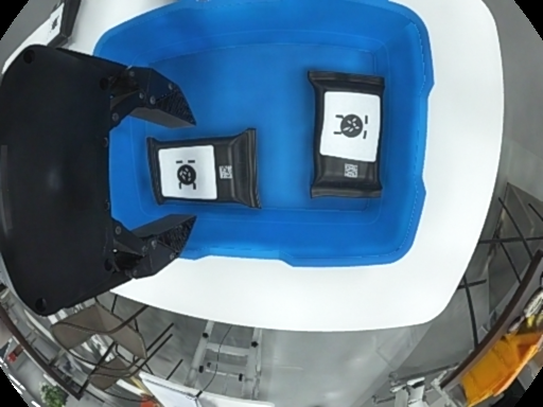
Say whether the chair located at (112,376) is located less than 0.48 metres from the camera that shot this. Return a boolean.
False
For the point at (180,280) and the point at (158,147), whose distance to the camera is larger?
The point at (180,280)
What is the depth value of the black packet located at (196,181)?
~0.218 metres
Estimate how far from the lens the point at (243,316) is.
~0.317 metres
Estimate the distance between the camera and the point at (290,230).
~0.215 metres
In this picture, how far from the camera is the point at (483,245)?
~1.019 metres
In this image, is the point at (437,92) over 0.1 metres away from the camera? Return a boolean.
True
